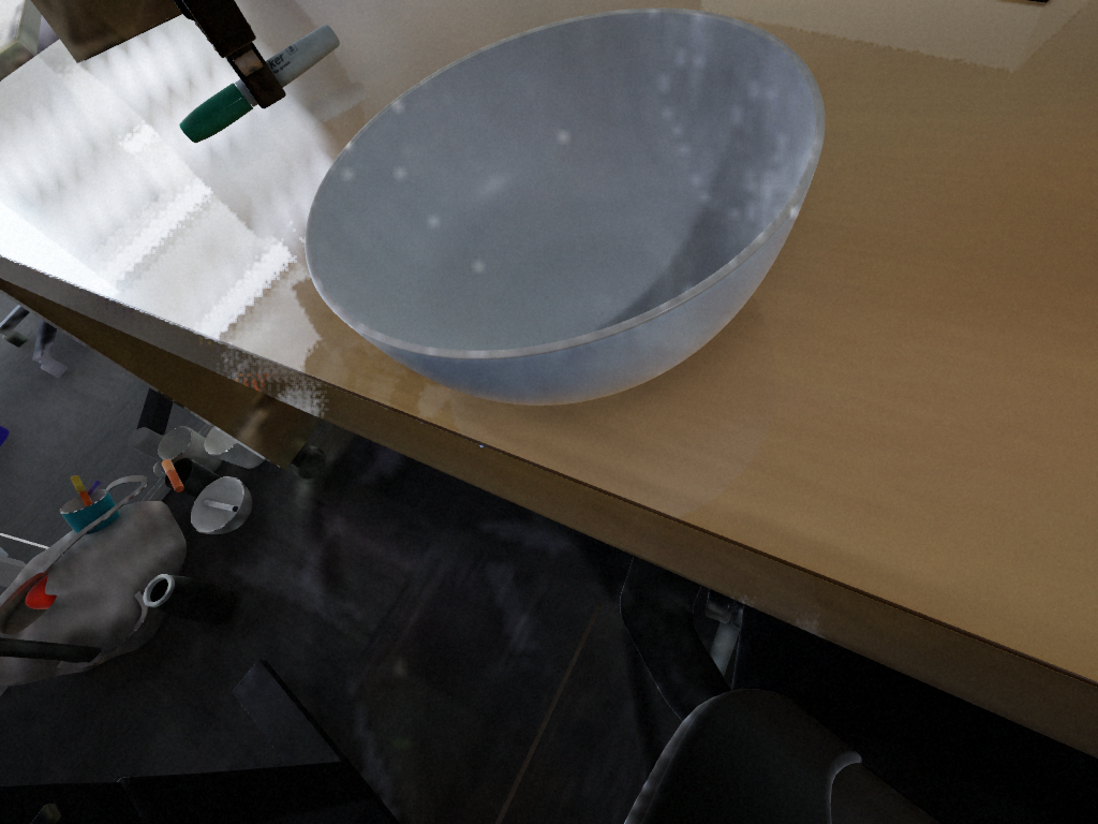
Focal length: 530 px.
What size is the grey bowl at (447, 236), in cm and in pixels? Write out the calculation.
Real size ≈ 17.0 cm
Edge pixels: (346, 323), (818, 87)
Size in pixels = √((818 − 346)² + (323 − 87)²) = 528 px
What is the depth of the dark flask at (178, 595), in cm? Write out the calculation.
Real size ≈ 17.4 cm
Edge pixels: (146, 587), (233, 611)
Size in pixels = √((233 − 146)² + (611 − 587)²) = 90 px
Distance = focal length × real size ÷ size in pixels = 530 × 17.4 ÷ 90 = 102.5 cm
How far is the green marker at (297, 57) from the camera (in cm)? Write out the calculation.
Real size ≈ 5.8 cm
Edge pixels: (273, 74), (335, 33)
Size in pixels = √((335 − 273)² + (74 − 33)²) = 74 px
Distance = focal length × real size ÷ size in pixels = 530 × 5.8 ÷ 74 = 41.5 cm
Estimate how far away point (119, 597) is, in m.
1.083
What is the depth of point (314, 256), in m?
0.183
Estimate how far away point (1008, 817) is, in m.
0.355
